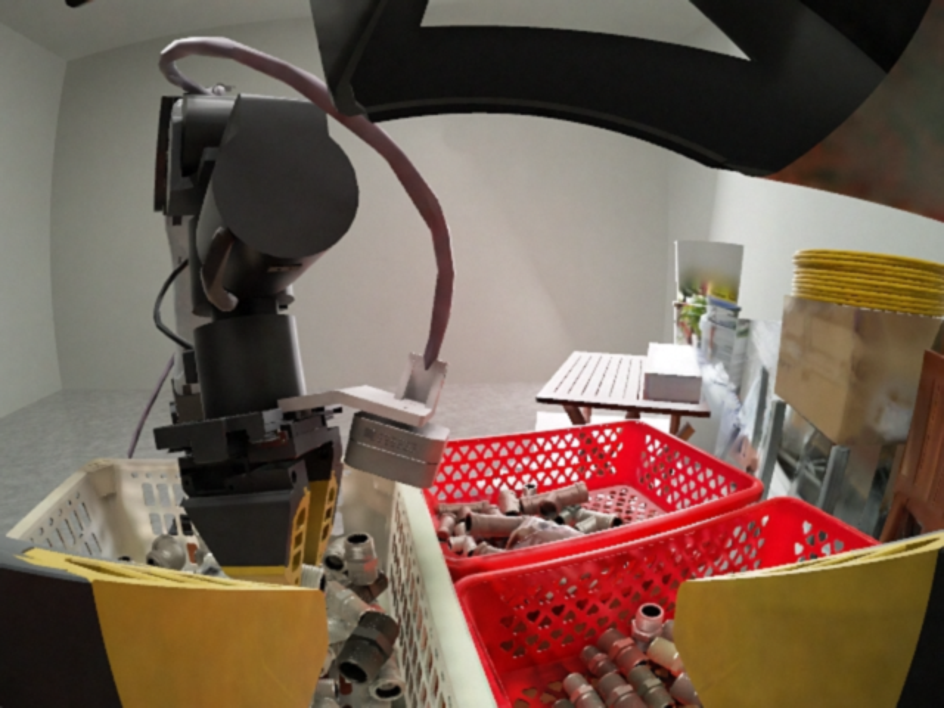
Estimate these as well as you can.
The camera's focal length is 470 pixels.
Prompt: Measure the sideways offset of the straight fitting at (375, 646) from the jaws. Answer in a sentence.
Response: Lining my fingers up with the straight fitting at (375, 646) takes a sideways move of 2.5 inches to the left.

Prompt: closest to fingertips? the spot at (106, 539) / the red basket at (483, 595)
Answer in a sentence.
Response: Among the spot at (106, 539) and the red basket at (483, 595), the end effector's fingertips are closer to the red basket at (483, 595).

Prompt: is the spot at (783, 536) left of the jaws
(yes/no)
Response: No

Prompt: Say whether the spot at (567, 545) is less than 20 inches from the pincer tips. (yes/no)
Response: Yes

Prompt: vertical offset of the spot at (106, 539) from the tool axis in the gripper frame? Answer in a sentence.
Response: The up/down offset of the spot at (106, 539) from the tool axis, in gripper coordinates, is 3.9 inches down.

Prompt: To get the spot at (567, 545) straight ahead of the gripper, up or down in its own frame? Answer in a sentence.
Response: In the end effector's frame, pointing straight at the spot at (567, 545) requires the gripper to move down.

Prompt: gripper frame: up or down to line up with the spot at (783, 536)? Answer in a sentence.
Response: In the gripper's own frame, pointing straight at the spot at (783, 536) requires the gripper to move down.

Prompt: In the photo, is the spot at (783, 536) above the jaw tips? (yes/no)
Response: Yes.

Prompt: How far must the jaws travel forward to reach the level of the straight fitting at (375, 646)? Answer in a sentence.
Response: Counting only the direction the gripper points, the straight fitting at (375, 646) is ahead of the jaw tips by 6.7 inches.

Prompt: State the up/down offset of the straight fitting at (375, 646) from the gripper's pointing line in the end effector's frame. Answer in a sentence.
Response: In the eye-in-hand camera, the up/down gap between the gripper's aim and the straight fitting at (375, 646) is 4.2 inches down.

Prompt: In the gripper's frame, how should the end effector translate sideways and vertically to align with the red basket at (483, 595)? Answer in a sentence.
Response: The alignment correction needed for the red basket at (483, 595) in the end effector's frame is 0.1 inches to the right and 3.6 inches down.

